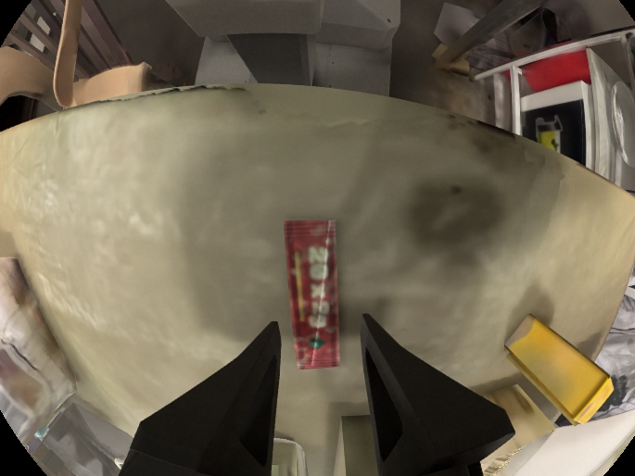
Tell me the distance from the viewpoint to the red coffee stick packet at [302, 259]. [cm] 12.1 centimetres
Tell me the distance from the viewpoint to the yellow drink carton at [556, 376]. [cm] 8.7 centimetres
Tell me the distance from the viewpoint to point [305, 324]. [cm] 12.9 centimetres
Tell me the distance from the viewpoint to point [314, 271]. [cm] 12.2 centimetres
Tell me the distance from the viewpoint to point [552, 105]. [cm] 39.7 centimetres
